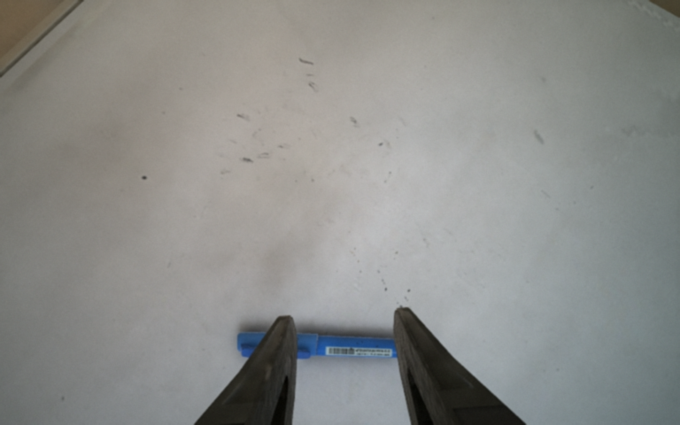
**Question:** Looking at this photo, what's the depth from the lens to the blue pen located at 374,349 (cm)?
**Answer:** about 16.4 centimeters

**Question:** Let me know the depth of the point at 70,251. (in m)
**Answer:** about 0.188 meters

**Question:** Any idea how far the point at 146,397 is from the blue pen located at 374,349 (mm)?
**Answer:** about 162 millimeters

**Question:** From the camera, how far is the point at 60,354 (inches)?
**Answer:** about 7.0 inches

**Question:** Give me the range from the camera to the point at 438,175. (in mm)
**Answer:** about 194 millimeters

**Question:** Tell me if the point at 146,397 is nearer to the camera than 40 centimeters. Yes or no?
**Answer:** yes

